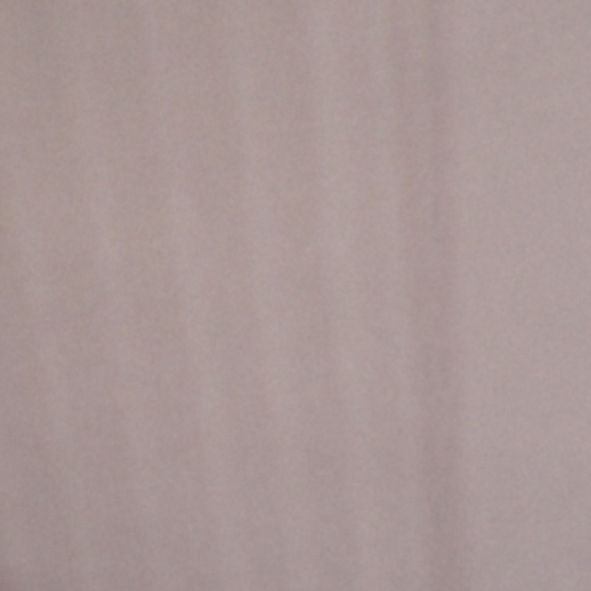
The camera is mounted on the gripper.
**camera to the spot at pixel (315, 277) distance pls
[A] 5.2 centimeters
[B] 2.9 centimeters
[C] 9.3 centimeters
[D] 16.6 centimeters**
[C] 9.3 centimeters

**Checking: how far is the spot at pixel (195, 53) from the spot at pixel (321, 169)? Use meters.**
0.015 meters.

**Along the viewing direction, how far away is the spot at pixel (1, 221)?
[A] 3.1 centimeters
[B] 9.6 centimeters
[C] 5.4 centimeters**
[B] 9.6 centimeters

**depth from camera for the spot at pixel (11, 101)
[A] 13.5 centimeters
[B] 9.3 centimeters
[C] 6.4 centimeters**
[B] 9.3 centimeters

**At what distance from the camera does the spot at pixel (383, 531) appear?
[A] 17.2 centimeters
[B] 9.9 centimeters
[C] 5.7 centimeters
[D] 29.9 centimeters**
[B] 9.9 centimeters

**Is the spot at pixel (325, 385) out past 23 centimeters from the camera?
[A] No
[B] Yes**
[A] No

